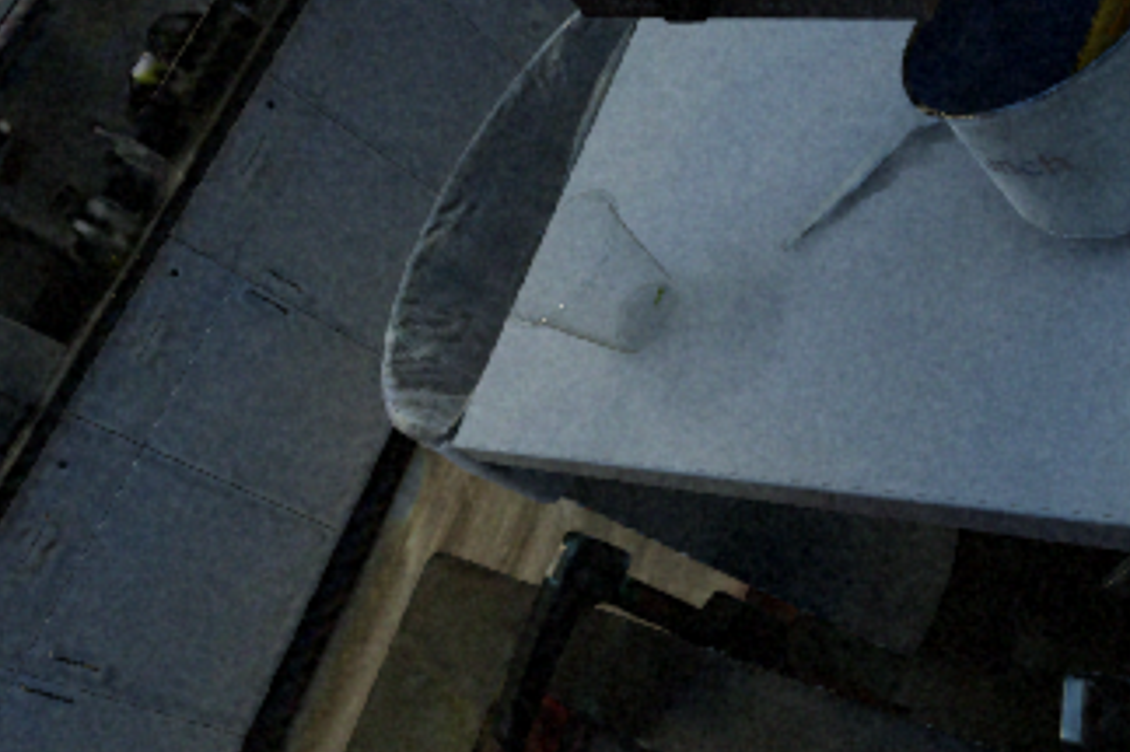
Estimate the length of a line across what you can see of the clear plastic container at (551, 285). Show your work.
Physical size ≈ 10.5 cm
Edges: (535, 231), (650, 345)
Size in the image = √((650 − 535)² + (345 − 231)²) = 162 px
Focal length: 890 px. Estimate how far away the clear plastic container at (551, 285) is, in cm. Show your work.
Depth = focal length × physical size ÷ size in the image = 890 × 10.5 ÷ 162 = 57.7 cm
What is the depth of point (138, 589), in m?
1.921
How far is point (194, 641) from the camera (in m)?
1.983
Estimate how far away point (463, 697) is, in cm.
42.8
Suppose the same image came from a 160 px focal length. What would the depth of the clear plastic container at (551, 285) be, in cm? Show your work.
Depth = focal length × physical size ÷ size in the image = 160 × 10.5 ÷ 162 = 10.4 cm
